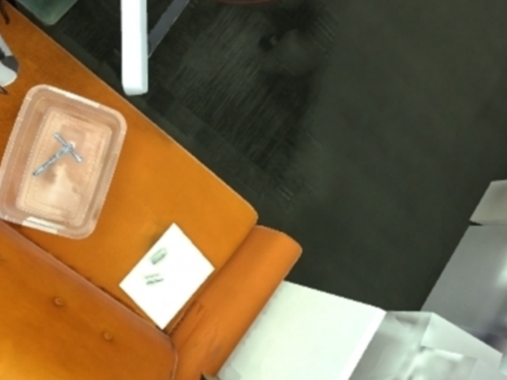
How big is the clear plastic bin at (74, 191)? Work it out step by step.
Real size ≈ 40.8 cm
Edge pixels: (37, 229), (81, 96)
Size in pixels = √((81 - 37)² + (229 - 96)²) = 140 px
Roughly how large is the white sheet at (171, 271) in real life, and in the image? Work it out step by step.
Real size ≈ 27.6 cm
Edge pixels: (140, 307), (194, 246)
Size in pixels = √((194 - 140)² + (307 - 246)²) = 81 px
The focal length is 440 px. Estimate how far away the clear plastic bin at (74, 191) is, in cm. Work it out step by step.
Depth = focal length · real size / size in pixels = 440 · 40.8 / 140 = 128.2 cm
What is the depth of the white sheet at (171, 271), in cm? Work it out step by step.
Depth = focal length · real size / size in pixels = 440 · 27.6 / 81 = 149.9 cm
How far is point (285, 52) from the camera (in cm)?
216.7
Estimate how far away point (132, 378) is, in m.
1.233
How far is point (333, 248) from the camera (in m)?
2.271
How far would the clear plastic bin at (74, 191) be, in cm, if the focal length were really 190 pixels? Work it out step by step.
Depth = focal length · real size / size in pixels = 190 · 40.8 / 140 = 55.4 cm
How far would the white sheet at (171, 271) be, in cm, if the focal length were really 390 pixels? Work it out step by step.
Depth = focal length · real size / size in pixels = 390 · 27.6 / 81 = 132.9 cm
